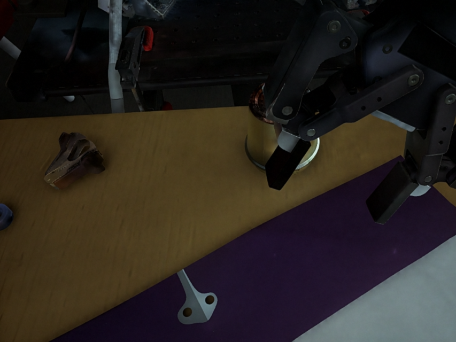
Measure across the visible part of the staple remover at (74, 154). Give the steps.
Actual size ≈ 5.0 cm
Opposite edges: (49, 166), (95, 146)
Size in pixels = √((95 − 49)² + (166 − 146)²) = 50 px
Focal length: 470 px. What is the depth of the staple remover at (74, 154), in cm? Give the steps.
Distance = focal length × actual size ÷ size in pixels = 470 × 5.0 ÷ 50 = 47.0 cm
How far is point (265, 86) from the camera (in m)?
0.25
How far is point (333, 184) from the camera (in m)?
0.44
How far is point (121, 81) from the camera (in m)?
0.50
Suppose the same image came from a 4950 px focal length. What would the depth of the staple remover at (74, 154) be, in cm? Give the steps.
Distance = focal length × actual size ÷ size in pixels = 4950 × 5.0 ÷ 50 = 495.0 cm
